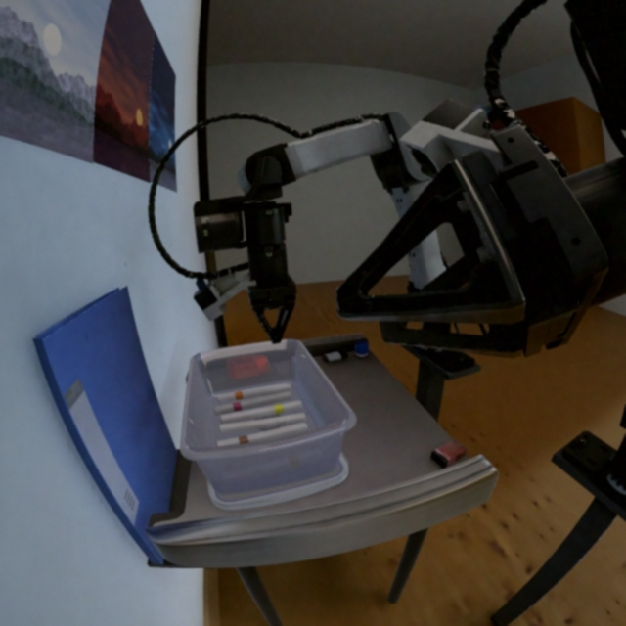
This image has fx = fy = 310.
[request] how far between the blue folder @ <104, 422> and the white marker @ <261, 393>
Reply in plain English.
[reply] The actual distance between the blue folder @ <104, 422> and the white marker @ <261, 393> is close to 271 mm.
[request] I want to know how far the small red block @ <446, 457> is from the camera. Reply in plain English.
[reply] In this image, the depth of the small red block @ <446, 457> is roughly 338 mm.
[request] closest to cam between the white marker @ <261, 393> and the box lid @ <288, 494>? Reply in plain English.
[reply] Looking at the white marker @ <261, 393> and the box lid @ <288, 494>, what sits nearer the lens is the box lid.
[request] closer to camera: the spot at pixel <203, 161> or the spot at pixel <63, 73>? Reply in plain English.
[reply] Between the spot at pixel <203, 161> and the spot at pixel <63, 73>, the one more in the foreground is the spot at pixel <63, 73>.
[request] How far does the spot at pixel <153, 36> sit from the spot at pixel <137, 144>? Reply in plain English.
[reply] Straight-line distance, the spot at pixel <137, 144> to the spot at pixel <153, 36>: 306 mm.
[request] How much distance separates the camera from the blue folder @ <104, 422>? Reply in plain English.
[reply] In camera coordinates, the blue folder @ <104, 422> has a depth of 266 mm.
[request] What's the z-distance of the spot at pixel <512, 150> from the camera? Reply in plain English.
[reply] Relative to the camera, the spot at pixel <512, 150> sits at a depth of 81 mm.
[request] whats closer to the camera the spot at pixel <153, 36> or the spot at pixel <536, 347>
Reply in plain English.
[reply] Comparing the spot at pixel <153, 36> and the spot at pixel <536, 347>, the smaller distance from the camera belongs to the spot at pixel <536, 347>.
